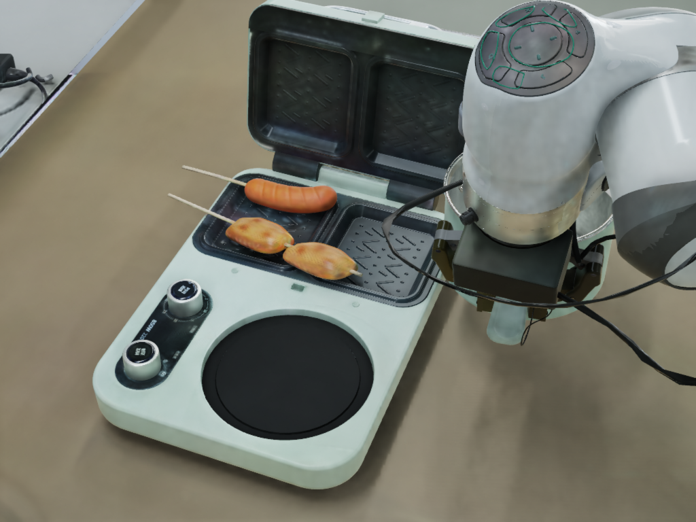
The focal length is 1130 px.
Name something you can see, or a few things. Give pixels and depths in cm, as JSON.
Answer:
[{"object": "orange sausage skewer", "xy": [276, 197], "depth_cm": 117.7}]

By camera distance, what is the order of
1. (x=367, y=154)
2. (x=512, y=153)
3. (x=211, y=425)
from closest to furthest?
(x=512, y=153)
(x=211, y=425)
(x=367, y=154)

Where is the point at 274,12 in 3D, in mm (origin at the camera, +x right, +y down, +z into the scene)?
(-74, -250, 1135)

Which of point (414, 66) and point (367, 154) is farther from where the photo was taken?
point (367, 154)

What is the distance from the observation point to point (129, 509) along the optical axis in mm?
977

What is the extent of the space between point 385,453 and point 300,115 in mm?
384

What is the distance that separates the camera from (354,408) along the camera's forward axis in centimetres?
100.3

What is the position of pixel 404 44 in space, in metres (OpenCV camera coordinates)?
(0.056, -0.212, 1.103)

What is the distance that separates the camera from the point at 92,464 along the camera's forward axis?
3.316 feet

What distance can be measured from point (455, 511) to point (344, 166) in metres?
0.40

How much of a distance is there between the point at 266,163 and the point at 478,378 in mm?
398

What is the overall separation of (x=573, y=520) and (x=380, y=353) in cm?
22.7

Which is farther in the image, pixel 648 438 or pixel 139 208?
pixel 139 208

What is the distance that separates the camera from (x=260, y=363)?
1.04 metres

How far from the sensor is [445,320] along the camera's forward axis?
3.754 ft

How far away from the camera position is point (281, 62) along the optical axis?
1.18m

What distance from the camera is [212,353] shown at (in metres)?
1.05

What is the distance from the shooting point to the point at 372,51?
111.9 cm
